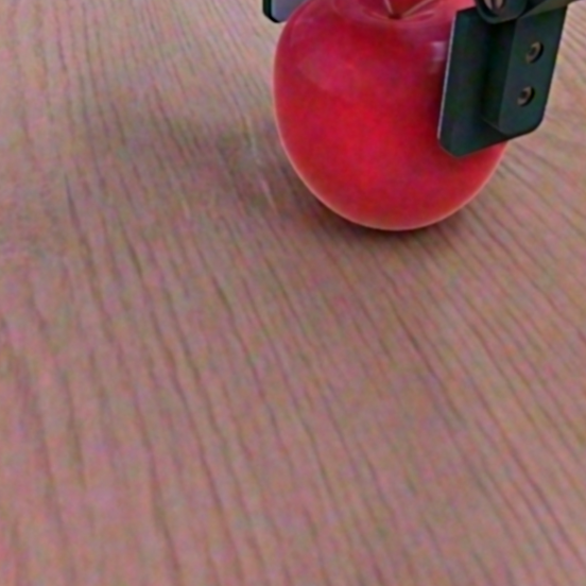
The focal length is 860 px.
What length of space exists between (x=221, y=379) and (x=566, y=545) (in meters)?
0.09

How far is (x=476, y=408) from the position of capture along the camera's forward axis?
222 mm

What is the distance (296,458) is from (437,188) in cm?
8.7

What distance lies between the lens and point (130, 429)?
21.5 centimetres

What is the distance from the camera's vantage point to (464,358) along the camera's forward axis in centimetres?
23.5

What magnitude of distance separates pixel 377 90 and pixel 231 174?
8.5 centimetres

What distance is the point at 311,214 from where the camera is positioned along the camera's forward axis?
281mm

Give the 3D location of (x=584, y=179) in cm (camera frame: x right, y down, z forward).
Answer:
(10.0, -3.9, 29.7)

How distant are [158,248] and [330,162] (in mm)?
63

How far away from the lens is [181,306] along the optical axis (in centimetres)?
24.8

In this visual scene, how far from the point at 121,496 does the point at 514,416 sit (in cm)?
9.7

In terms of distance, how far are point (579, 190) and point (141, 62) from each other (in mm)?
188

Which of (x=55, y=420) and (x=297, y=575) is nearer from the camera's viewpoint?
(x=297, y=575)

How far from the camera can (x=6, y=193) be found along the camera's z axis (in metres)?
0.29

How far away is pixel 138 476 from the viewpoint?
206 millimetres

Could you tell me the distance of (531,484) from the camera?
0.21 meters

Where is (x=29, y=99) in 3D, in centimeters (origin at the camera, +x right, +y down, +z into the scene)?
(-10.7, -7.8, 33.7)

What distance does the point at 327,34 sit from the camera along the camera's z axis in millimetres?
234

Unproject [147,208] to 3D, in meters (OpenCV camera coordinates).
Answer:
(-0.049, -0.028, 0.283)
